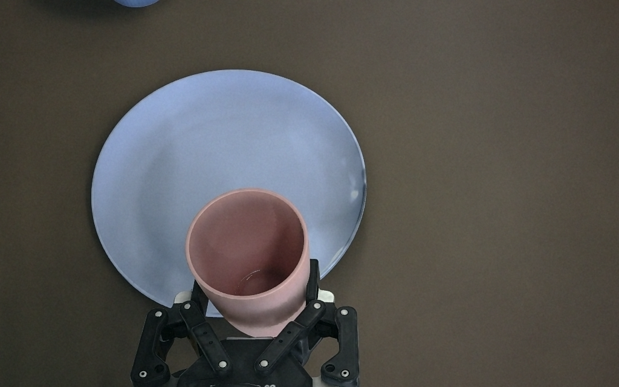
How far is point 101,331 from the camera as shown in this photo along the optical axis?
84.0 centimetres

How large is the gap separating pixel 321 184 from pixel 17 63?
0.311 meters

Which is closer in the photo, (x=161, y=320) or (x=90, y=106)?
(x=161, y=320)

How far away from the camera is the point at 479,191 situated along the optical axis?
86.3 centimetres

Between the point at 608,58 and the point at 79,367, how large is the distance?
0.506 meters

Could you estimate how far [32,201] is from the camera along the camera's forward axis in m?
0.900

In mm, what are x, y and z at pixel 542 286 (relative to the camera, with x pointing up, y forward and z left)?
(-71, 821, -179)

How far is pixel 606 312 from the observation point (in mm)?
806

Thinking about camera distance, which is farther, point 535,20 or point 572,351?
point 535,20

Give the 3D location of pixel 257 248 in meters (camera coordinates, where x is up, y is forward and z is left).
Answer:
(-0.039, 0.752, 0.036)

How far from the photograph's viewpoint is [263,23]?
37.83 inches

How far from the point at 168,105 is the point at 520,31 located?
1.020ft

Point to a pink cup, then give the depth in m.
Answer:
(268,250), 0.754 m

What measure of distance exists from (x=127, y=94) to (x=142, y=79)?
0.019 m

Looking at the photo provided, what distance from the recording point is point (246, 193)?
694mm

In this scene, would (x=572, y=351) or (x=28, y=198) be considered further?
(x=28, y=198)

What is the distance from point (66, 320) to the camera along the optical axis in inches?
33.36

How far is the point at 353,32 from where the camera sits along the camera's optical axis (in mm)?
946
